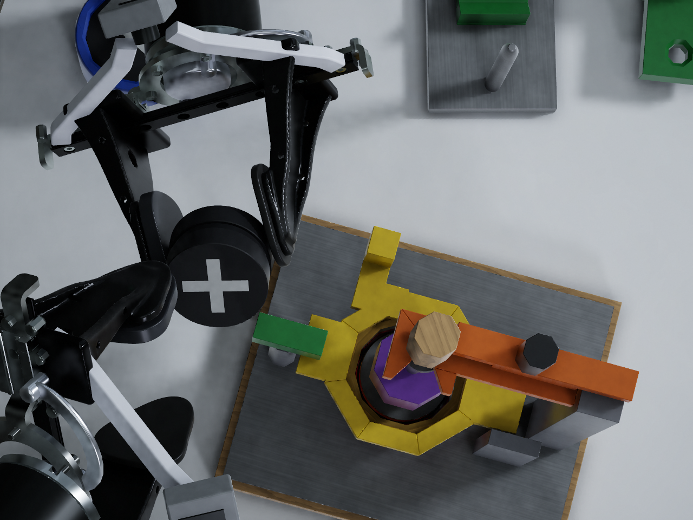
Any idea how far the spot at pixel (72, 448) is from the spot at pixel (456, 87) in mm?
284 millimeters
Check whether the distance from the camera to the black cylinder at (204, 254) exceeds 2100 millimeters. Write 1 for yes and 0 for no.
0
Range to the spot at pixel (72, 448) in mm?
1176 millimeters
Estimate the distance from the camera to the spot at pixel (654, 68). I need it in mm.
1202 millimeters
How much distance separates the camera from the spot at pixel (57, 97) in mm?
1205 millimeters
distance from camera to the spot at pixel (483, 429) in mm?
1170 millimeters
What distance separates the spot at pixel (524, 32) from the camera in mm?
1217 millimeters
How far from the camera would you say the spot at pixel (289, 509) is in mm?
1178 millimeters
